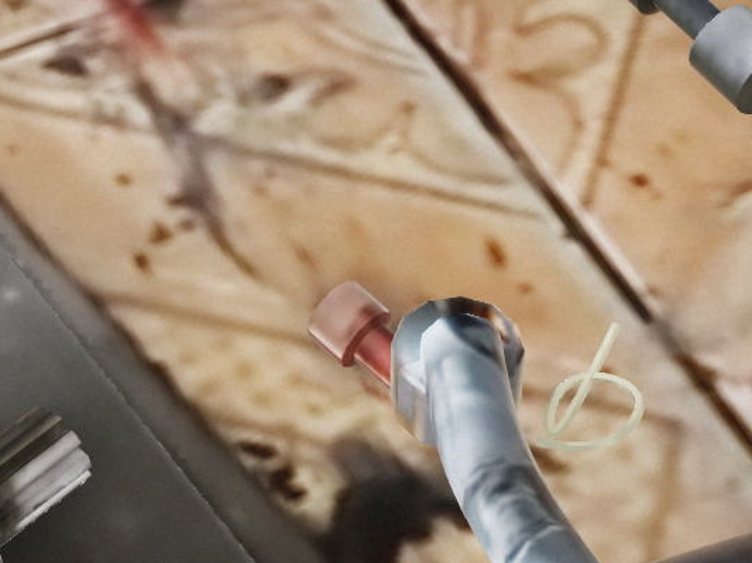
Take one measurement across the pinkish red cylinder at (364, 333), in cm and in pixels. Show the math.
Physical size ~ 1.4 cm
Opposite edges: (339, 363), (387, 309)
Size in pixels = sqrt((387 - 339)**2 + (363 - 309)**2) = 72 px
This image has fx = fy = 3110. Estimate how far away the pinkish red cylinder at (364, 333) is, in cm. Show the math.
Distance = focal length * physical size / size in pixels = 3110 * 1.4 / 72 = 60.5 cm
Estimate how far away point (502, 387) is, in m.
0.493
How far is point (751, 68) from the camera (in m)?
0.600
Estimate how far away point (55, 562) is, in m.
0.573
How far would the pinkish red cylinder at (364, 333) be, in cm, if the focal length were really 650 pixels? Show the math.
Distance = focal length * physical size / size in pixels = 650 * 1.4 / 72 = 12.6 cm
